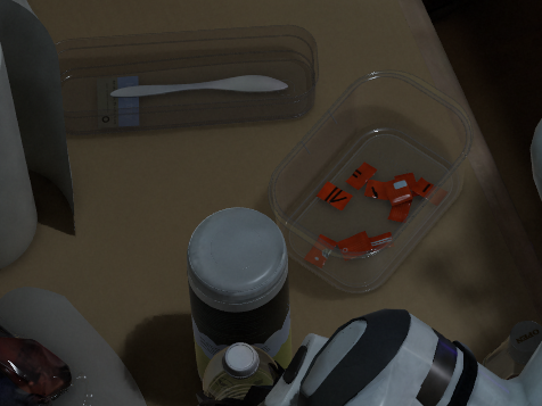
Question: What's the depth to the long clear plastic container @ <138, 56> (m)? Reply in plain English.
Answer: The camera's distance to the long clear plastic container @ <138, 56> comes out to 2.65 metres.

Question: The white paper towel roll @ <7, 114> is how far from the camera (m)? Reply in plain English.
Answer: Along the camera's viewing axis, the white paper towel roll @ <7, 114> is 2.39 metres out.

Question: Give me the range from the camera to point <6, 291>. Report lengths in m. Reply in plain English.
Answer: Measured from the camera, point <6, 291> is 2.55 metres away.

